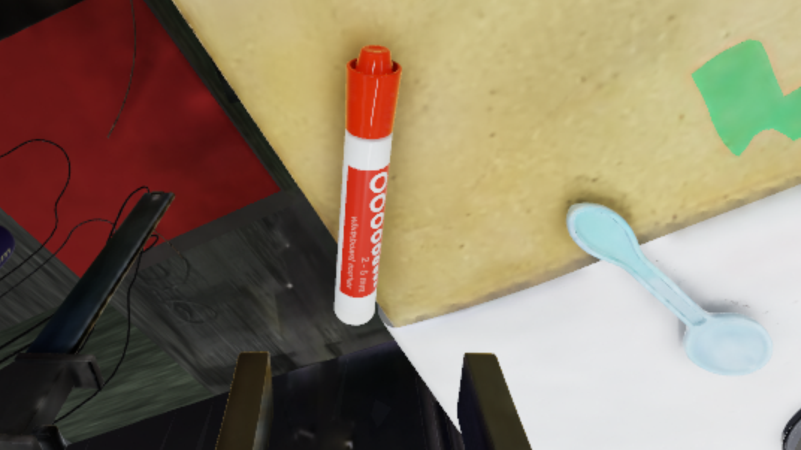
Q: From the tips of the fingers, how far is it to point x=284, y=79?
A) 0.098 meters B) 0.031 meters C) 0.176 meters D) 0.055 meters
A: A
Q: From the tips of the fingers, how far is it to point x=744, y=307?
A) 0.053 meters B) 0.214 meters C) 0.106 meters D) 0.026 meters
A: B
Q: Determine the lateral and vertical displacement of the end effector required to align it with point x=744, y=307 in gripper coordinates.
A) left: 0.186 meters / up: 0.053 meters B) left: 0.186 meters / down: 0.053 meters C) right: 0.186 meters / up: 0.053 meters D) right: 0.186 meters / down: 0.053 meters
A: D
